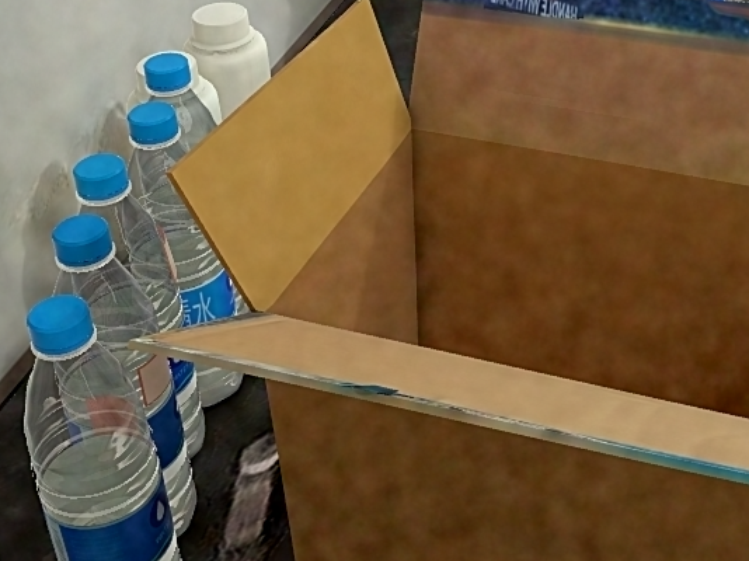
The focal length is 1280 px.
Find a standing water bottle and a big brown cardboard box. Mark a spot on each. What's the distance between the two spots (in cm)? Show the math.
Standing water bottle: pixel (111, 443), depth ≈ 64.8 cm
Big brown cardboard box: pixel (599, 445), depth ≈ 44.5 cm
Difference across the image ≈ 23.5 cm
Depth difference = 64.8 − 44.5 = 20.3 cm
Total distance = √(difference across the image² + depth difference²) = √(23.5² + 20.3²) = 31.1 cm
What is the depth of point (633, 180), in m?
0.720
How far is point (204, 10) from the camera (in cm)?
101.1
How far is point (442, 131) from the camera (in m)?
0.752
